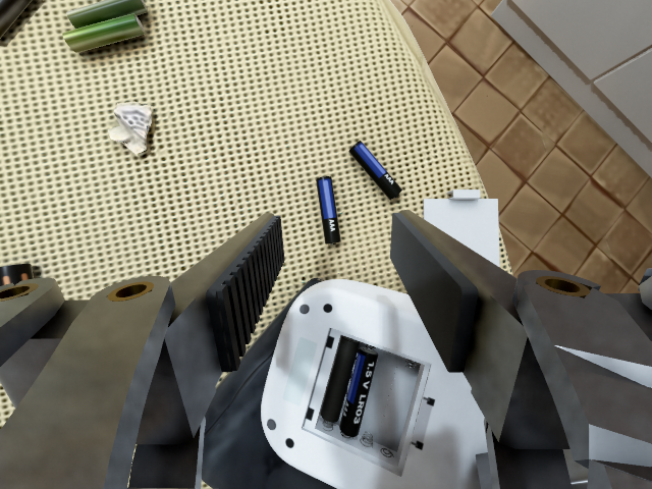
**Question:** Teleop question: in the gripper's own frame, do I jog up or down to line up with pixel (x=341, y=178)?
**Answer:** up

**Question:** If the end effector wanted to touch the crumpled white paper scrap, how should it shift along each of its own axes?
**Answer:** left 122 mm, up 51 mm, forward 68 mm

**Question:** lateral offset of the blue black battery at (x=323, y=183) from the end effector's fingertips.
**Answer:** left 8 mm

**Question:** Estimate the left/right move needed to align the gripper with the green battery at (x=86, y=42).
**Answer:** left 152 mm

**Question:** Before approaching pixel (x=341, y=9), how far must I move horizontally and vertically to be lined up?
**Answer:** right 3 mm, up 124 mm

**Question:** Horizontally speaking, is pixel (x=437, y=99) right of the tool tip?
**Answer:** yes

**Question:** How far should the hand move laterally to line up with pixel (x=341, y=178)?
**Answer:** right 4 mm

